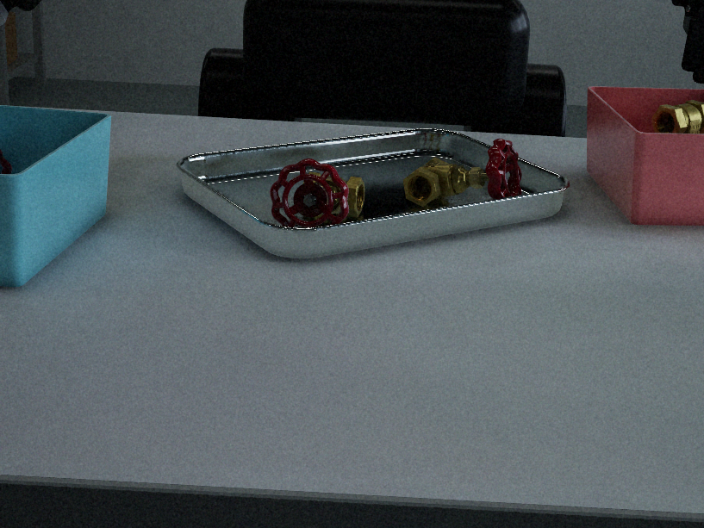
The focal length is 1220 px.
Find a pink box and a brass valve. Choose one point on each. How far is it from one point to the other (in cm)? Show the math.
Pink box: pixel (670, 189), depth ≈ 81.2 cm
Brass valve: pixel (439, 171), depth ≈ 82.3 cm
Difference in the image plane ≈ 15.4 cm
Depth difference = 82.3 − 81.2 = 1.1 cm
Straight-line distance = √(difference in the image plane² + depth difference²) = √(15.4² + 1.1²) = 15.4 cm
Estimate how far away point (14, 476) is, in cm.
48.1
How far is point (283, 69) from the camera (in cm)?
112.4
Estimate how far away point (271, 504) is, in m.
0.482
